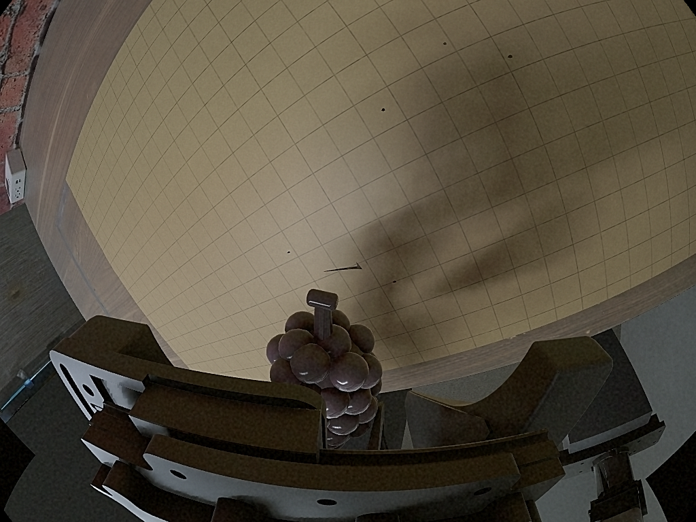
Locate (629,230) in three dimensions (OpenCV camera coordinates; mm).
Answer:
(213, -23, 148)

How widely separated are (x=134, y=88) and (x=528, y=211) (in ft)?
1.210

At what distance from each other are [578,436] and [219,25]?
621 millimetres

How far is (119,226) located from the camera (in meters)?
0.302

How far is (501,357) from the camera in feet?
0.769

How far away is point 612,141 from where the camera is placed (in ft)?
0.419

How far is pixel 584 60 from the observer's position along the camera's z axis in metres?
0.111

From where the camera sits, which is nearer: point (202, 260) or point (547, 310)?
point (547, 310)

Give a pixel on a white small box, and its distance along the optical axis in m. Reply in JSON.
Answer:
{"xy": [23, 189], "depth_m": 0.393}

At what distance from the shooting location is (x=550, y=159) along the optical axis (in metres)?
0.151

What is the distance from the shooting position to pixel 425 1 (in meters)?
0.126

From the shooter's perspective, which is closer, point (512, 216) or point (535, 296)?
point (512, 216)

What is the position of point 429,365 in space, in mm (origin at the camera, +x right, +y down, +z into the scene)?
(78, 100, 261)

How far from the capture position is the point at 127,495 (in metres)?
0.025

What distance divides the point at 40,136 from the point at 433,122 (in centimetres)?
66.1

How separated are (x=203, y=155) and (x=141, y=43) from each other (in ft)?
0.495

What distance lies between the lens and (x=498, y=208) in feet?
0.581

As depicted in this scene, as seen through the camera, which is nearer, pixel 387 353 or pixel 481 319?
pixel 481 319
